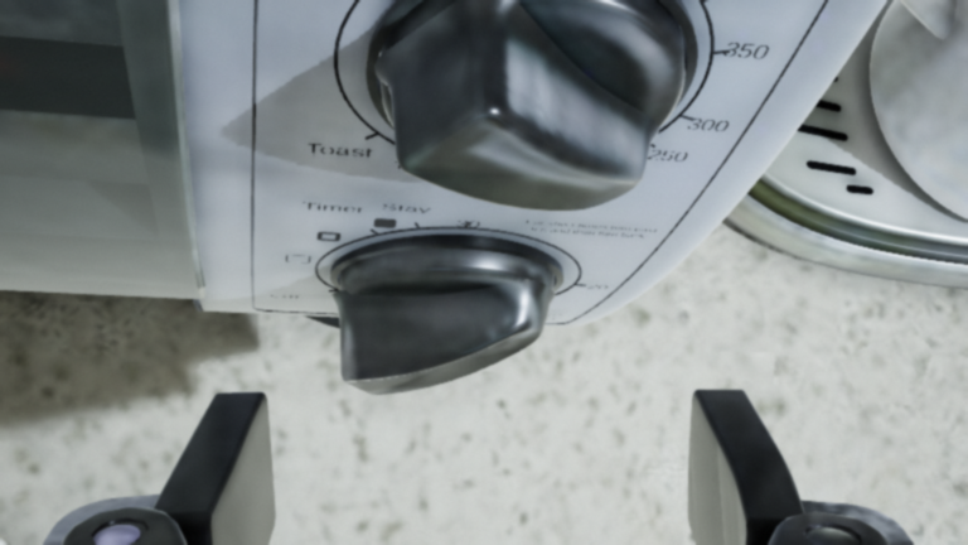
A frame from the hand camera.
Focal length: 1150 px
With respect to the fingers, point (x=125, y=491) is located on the left.
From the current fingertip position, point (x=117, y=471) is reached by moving 7.8 cm left, 3.9 cm down and 6.6 cm forward.
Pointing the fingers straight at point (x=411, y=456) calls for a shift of 1.6 cm left and 4.2 cm down.
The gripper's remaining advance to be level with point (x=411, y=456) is 7.9 cm.
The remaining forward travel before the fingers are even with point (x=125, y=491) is 6.4 cm.
